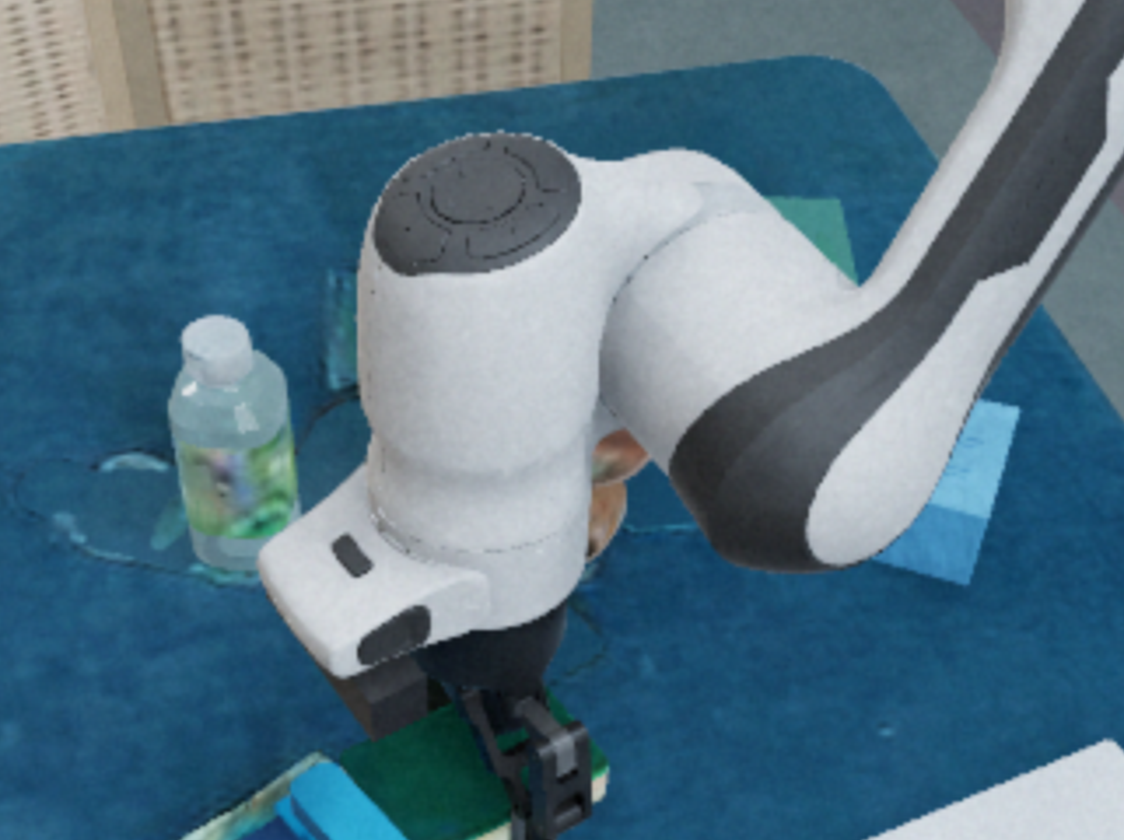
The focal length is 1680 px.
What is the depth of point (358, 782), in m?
0.792
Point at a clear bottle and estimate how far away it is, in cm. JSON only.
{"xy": [239, 467], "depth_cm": 85.8}
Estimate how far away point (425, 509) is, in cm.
62.0
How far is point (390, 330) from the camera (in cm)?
56.4
